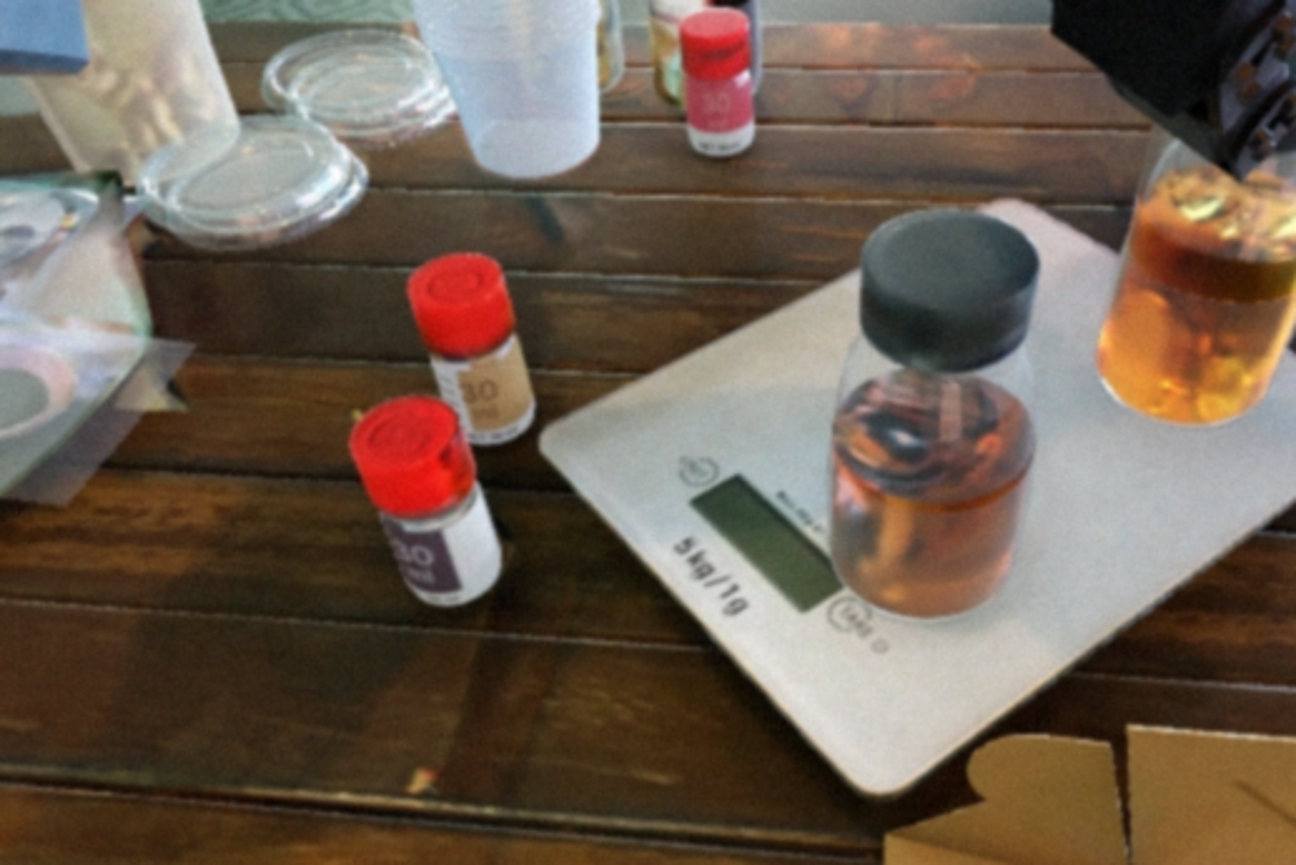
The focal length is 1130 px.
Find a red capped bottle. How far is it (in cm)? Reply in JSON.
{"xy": [444, 567], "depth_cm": 28.0}
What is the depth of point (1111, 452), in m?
0.295
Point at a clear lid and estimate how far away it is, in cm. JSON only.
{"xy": [364, 73], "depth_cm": 45.4}
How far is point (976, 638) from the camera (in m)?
0.257
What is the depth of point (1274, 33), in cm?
15.6
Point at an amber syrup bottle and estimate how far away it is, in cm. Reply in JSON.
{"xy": [933, 487], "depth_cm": 22.4}
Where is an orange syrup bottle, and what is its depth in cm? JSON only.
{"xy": [1174, 312], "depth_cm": 26.1}
